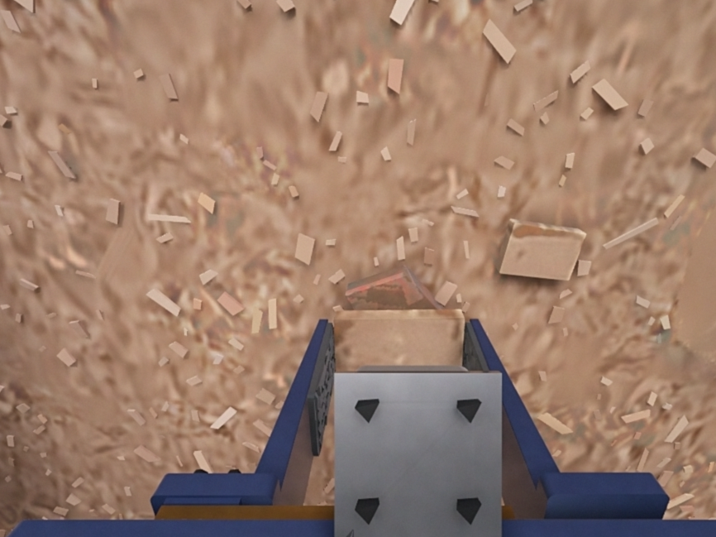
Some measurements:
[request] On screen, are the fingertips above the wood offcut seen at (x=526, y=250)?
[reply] no
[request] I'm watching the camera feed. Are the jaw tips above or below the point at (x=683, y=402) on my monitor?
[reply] above
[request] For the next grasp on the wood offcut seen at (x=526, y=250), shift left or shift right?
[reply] right
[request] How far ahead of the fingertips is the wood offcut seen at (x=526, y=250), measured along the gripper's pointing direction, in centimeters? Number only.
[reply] 2.3
